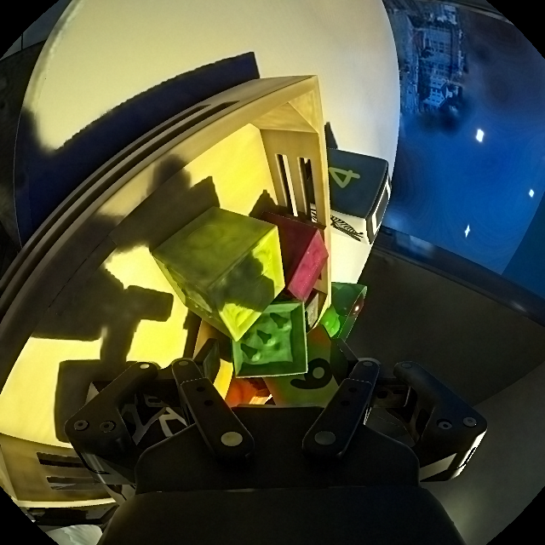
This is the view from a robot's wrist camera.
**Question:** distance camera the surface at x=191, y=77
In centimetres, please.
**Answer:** Close to 9.8 cm.

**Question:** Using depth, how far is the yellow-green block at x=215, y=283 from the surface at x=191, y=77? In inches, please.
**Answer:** It comes to 4.6 in.

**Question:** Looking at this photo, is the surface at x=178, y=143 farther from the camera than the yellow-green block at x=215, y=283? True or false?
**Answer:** false

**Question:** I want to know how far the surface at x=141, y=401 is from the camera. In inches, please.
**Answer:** The depth is 3.8 in.

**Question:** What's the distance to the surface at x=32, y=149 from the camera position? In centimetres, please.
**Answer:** The surface at x=32, y=149 sits about 5.3 cm away.

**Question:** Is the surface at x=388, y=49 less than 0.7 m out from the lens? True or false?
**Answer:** true

